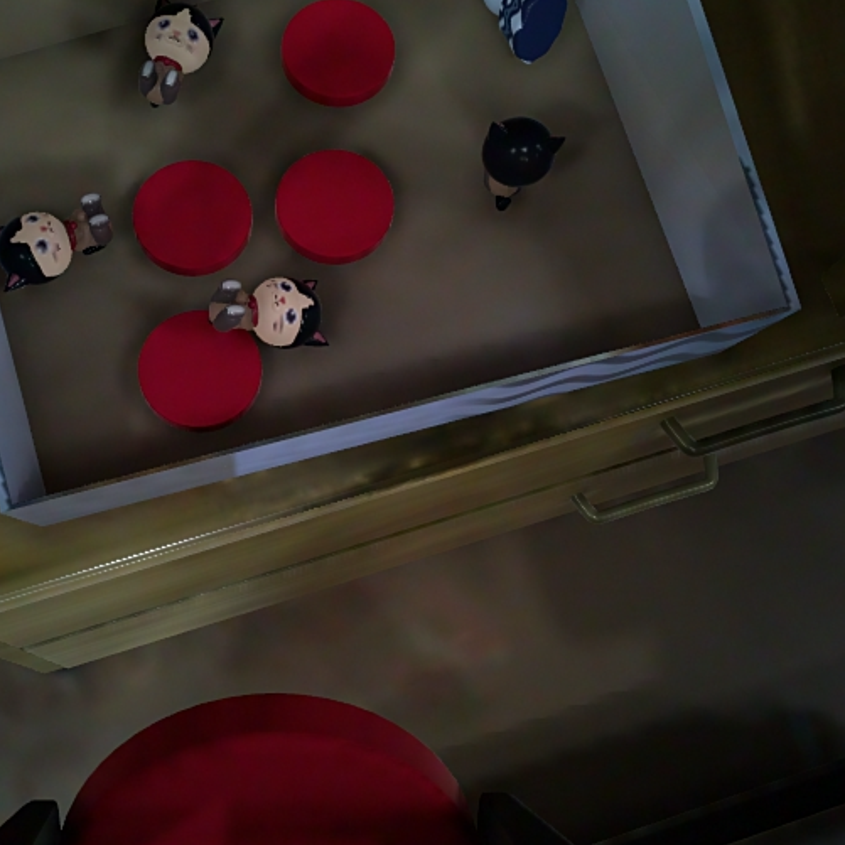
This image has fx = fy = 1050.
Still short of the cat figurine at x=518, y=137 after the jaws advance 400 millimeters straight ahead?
No
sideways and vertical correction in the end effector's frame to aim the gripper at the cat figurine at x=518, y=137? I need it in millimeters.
Right 92 millimeters; up 45 millimeters
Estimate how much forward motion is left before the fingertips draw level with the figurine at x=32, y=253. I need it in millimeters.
Around 290 millimeters
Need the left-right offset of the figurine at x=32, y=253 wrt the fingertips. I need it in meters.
Left 0.079 meters
